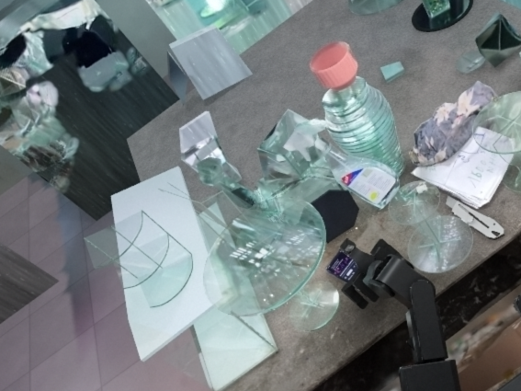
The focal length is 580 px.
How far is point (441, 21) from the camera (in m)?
1.775
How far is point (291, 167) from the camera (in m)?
1.434
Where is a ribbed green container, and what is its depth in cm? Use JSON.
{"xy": [375, 140], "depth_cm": 133.7}
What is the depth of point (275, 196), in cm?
152.8
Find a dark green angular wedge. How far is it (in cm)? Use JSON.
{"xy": [492, 42], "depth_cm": 150.3}
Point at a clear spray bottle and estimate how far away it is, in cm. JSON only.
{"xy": [346, 171], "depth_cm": 135.7}
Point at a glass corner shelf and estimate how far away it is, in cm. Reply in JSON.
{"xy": [141, 258], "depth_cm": 125.0}
